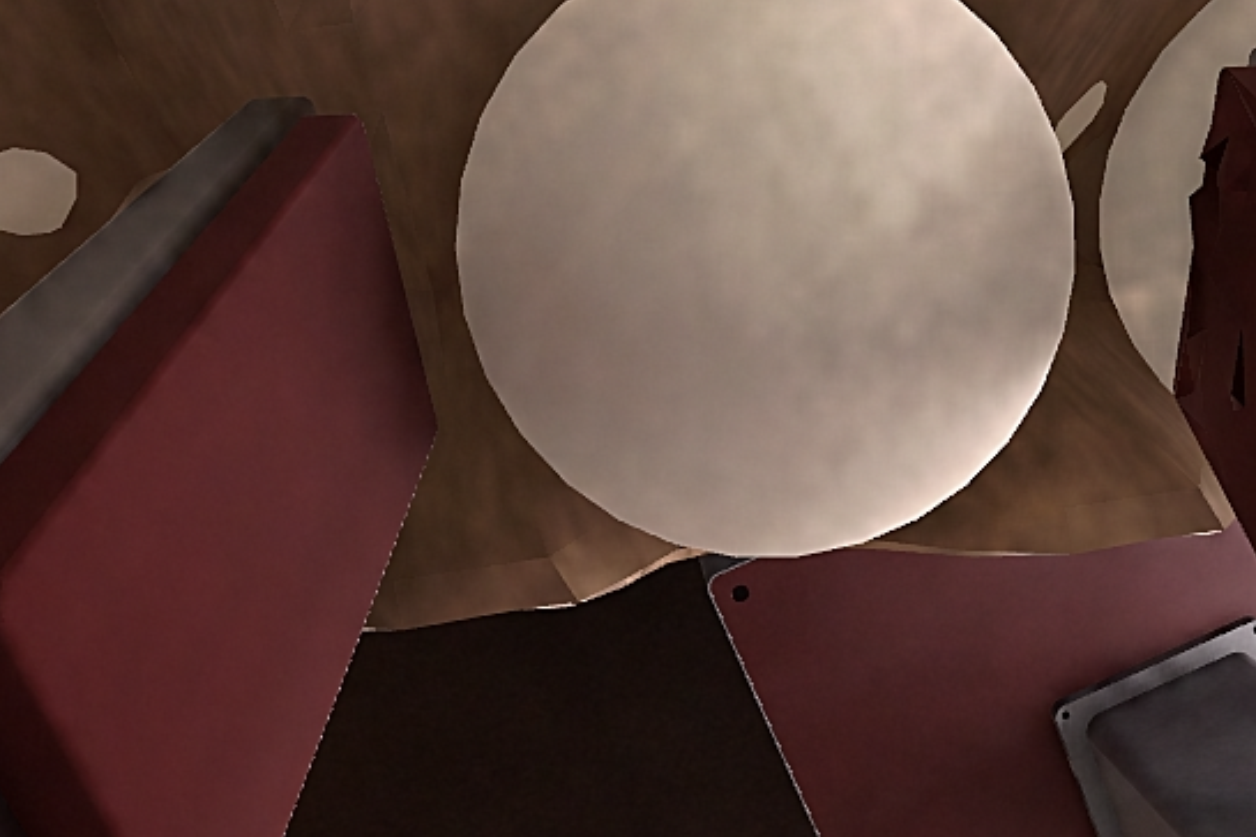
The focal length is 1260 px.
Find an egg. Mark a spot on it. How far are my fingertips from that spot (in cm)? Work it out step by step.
Where the fingertips would meet: pixel (790, 259), depth ~ 7.7 cm
Egg: pixel (761, 137), depth ~ 6.6 cm
Forward = object depth - fingertip depth = 6.6 - 7.7 = -1.1 cm
Right of the fingertips ~ -0.1 cm
Down from the fingertips ~ -0.4 cm
Total distance = sqrt(forward**2 + right**2 + down**2) = sqrt((-1.1)**2 + (-0.1)**2 + (-0.4)**2) = 1.2 cm
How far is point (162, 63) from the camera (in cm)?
10.4
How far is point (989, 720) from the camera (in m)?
0.961
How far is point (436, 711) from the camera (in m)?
1.207
